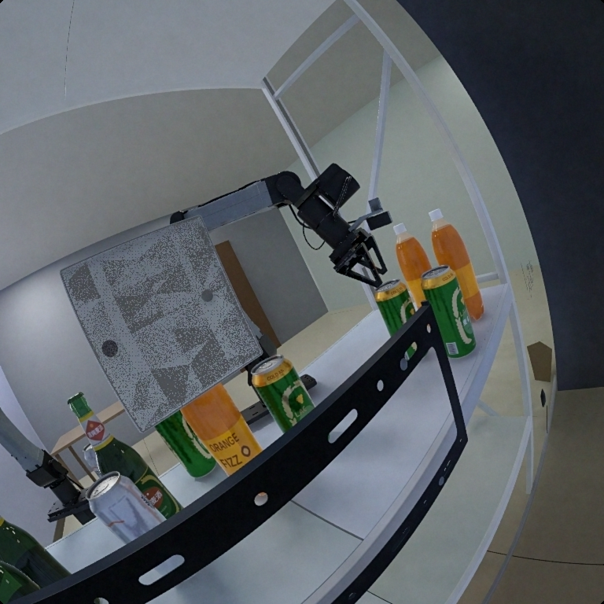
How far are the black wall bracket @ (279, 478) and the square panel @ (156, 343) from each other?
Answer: 0.105 meters
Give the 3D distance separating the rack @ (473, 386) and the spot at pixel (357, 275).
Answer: 0.273 meters
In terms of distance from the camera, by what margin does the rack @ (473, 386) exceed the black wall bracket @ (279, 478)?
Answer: 0.243 meters
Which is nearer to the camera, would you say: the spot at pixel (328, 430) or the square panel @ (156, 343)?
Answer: the square panel @ (156, 343)
